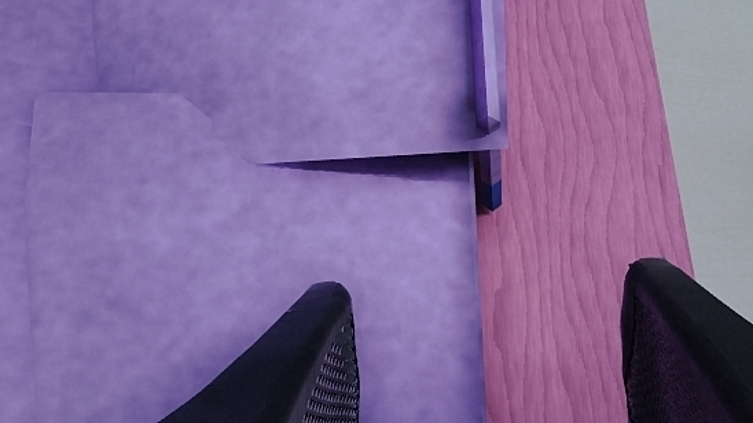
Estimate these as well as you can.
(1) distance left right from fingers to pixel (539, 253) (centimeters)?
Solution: right by 1.4 centimeters
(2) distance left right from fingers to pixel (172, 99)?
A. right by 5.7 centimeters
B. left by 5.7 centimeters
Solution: B. left by 5.7 centimeters
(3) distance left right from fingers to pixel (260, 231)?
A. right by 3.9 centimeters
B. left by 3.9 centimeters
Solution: B. left by 3.9 centimeters
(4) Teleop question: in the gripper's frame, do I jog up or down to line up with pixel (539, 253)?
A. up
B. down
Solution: B. down
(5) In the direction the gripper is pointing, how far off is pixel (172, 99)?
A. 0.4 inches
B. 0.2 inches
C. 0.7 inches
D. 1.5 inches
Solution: D. 1.5 inches
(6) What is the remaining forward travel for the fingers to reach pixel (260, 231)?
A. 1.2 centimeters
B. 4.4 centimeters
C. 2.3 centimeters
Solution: C. 2.3 centimeters
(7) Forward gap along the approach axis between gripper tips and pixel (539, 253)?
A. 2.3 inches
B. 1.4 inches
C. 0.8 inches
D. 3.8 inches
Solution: A. 2.3 inches
